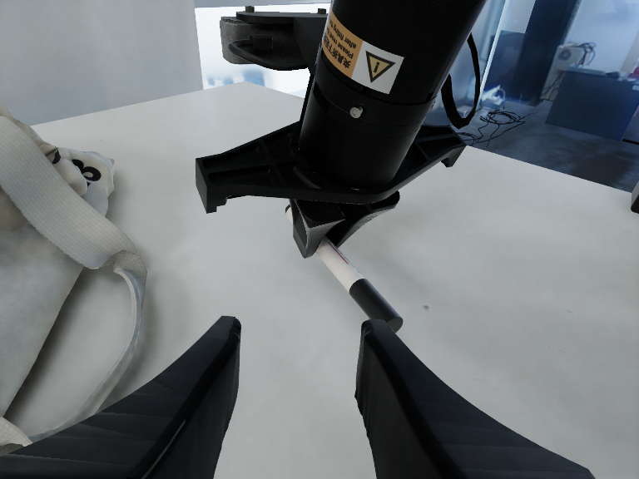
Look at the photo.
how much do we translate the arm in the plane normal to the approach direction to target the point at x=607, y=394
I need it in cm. 18 cm to the right; 10 cm down
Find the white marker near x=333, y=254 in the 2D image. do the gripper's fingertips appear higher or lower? lower
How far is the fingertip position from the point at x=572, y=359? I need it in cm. ~23 cm
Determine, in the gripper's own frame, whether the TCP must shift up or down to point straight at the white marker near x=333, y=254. down
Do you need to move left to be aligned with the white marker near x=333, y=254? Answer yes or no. no
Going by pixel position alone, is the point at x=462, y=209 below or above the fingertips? above
